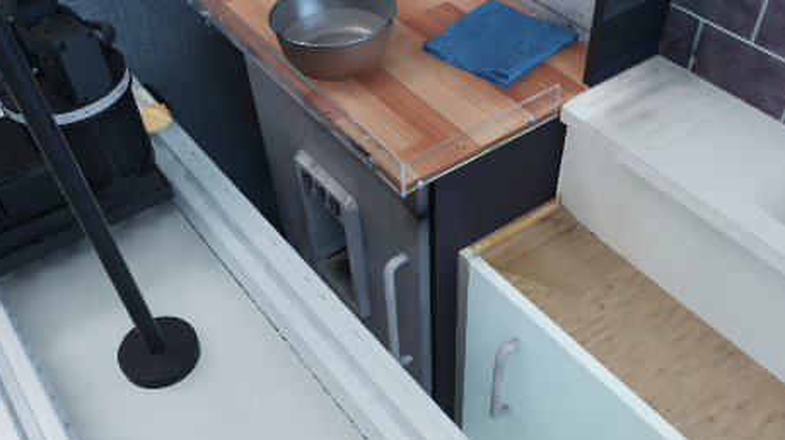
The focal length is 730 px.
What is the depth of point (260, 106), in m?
0.87
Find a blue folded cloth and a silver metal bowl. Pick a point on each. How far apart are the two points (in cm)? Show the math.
Blue folded cloth: pixel (488, 36), depth ≈ 70.1 cm
Silver metal bowl: pixel (311, 24), depth ≈ 72.7 cm
Difference in the image plane ≈ 17.4 cm
Depth difference = 72.7 - 70.1 = 2.6 cm
Straight-line distance = √(difference in the image plane² + depth difference²) = √(17.4² + 2.6²) = 17.6 cm
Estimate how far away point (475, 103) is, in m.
0.65
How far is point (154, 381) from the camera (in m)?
0.53
